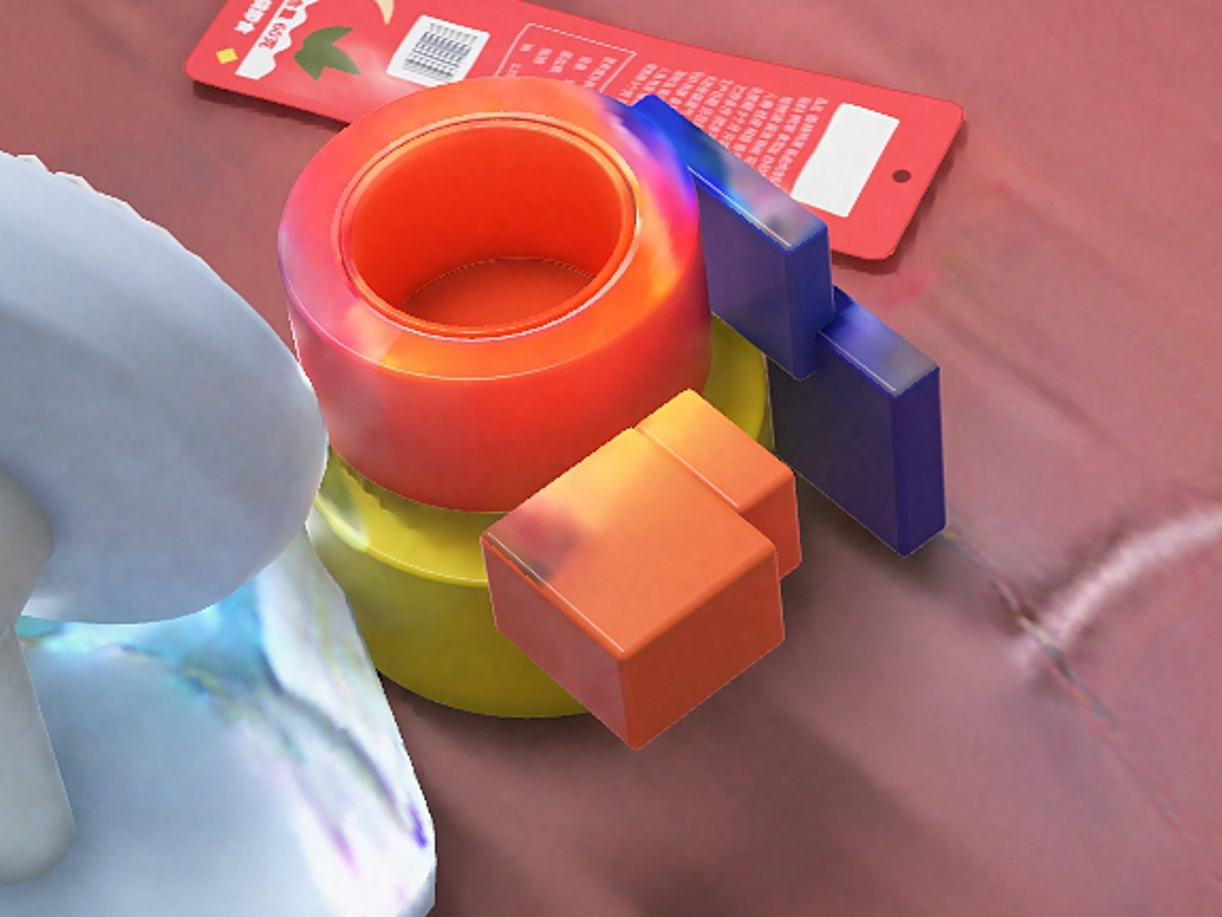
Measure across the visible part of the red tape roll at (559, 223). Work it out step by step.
True size: about 12.6 cm
Edges: (422, 504), (801, 204)
Size in the image = sqrt((801 - 422)^2 + (504 - 204)^2) = 483 px
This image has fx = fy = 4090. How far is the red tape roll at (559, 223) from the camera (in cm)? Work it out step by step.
Distance = focal length * true size / size in the image = 4090 * 12.6 / 483 = 106.7 cm
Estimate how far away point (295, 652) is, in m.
1.078
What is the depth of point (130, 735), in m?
1.064
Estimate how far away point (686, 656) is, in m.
0.989
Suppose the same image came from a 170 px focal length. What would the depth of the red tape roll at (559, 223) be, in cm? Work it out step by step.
Distance = focal length * true size / size in the image = 170 * 12.6 / 483 = 4.4 cm
